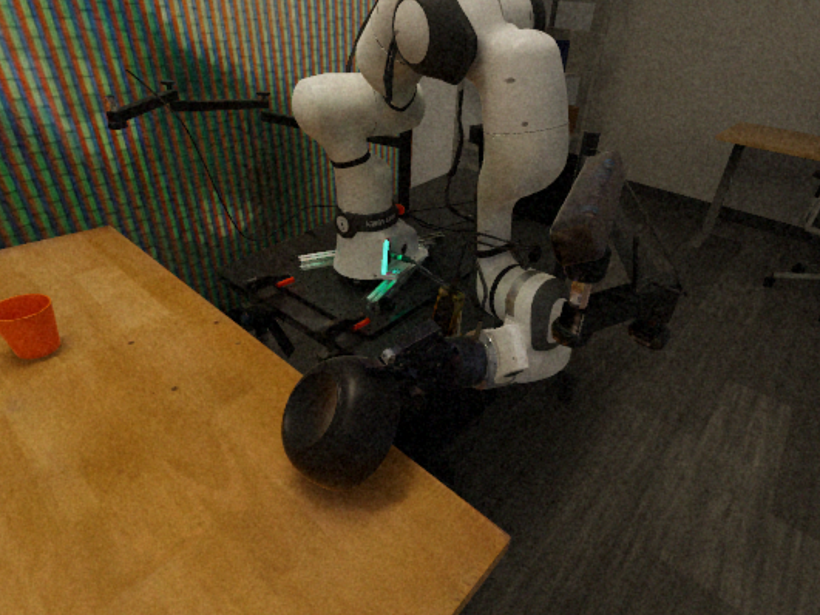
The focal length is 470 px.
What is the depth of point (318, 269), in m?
1.069
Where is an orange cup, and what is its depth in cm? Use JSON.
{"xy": [31, 322], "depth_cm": 71.6}
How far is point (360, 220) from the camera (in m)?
0.937
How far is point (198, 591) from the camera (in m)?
0.488
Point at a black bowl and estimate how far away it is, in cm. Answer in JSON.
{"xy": [323, 441], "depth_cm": 53.8}
